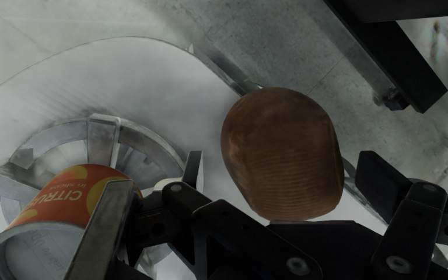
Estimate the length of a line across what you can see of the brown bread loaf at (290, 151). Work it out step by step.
Real size ≈ 6.4 cm
Edge pixels: (226, 168), (337, 140)
Size in pixels = √((337 - 226)² + (168 - 140)²) = 114 px
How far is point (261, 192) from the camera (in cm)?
14.9
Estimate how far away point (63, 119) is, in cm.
18.6
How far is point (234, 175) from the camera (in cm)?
16.6
